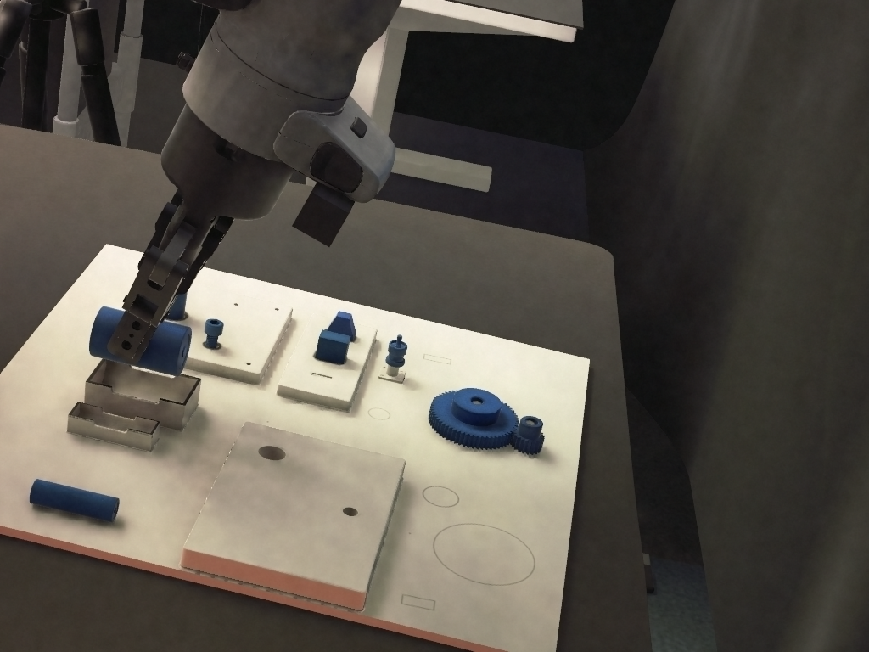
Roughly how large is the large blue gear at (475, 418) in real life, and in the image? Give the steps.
True size ≈ 6.0 cm
Edges: (430, 406), (515, 429)
Size in the image = √((515 − 430)² + (429 − 406)²) = 88 px
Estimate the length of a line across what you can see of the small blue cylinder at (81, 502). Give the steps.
True size ≈ 5.1 cm
Edges: (30, 490), (117, 511)
Size in the image = √((117 − 30)² + (511 − 490)²) = 89 px
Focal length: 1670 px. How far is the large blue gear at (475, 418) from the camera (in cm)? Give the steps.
Depth = focal length × true size / size in the image = 1670 × 6.0 / 88 = 113.9 cm
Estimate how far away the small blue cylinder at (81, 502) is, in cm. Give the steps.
Depth = focal length × true size / size in the image = 1670 × 5.1 / 89 = 95.7 cm
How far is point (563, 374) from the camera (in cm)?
124.8
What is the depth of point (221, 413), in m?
1.103
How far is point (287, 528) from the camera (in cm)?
97.6
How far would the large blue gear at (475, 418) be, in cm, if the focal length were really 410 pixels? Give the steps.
Depth = focal length × true size / size in the image = 410 × 6.0 / 88 = 28.0 cm
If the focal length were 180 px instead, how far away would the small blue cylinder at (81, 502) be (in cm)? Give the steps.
Depth = focal length × true size / size in the image = 180 × 5.1 / 89 = 10.3 cm
